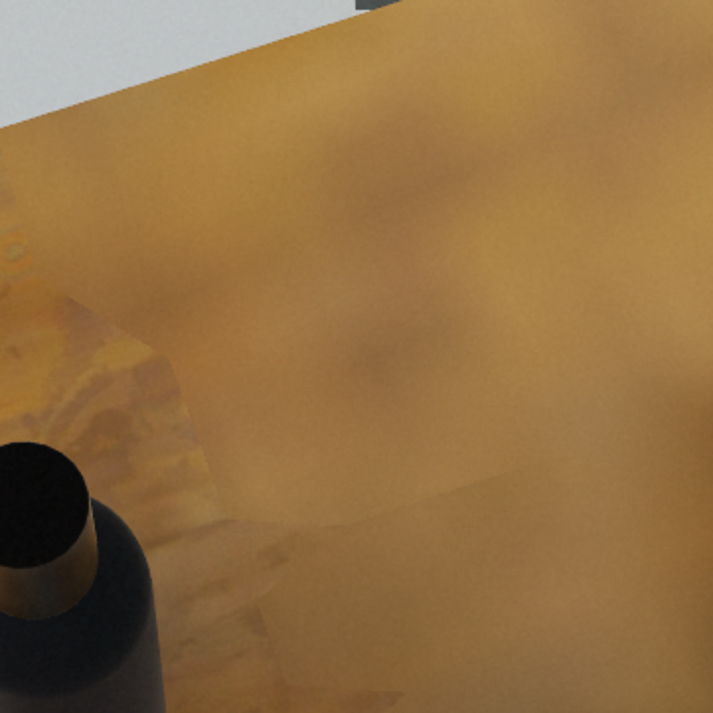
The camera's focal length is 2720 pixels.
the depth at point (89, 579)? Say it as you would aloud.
four hundred forty-seven millimetres
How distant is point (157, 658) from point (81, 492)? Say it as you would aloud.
eighty-four millimetres
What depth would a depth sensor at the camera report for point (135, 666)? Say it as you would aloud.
four hundred seventy-six millimetres
